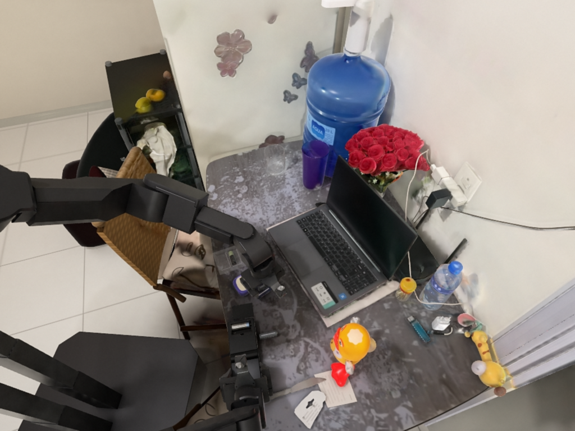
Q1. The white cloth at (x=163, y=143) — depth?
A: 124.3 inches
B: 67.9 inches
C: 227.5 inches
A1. B: 67.9 inches

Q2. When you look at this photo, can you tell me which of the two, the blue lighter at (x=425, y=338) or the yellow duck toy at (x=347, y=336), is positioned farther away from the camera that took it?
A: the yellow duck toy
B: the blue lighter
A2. B: the blue lighter

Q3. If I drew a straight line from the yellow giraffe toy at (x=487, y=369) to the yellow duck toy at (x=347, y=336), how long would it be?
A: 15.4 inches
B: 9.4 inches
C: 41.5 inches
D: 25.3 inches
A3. A: 15.4 inches

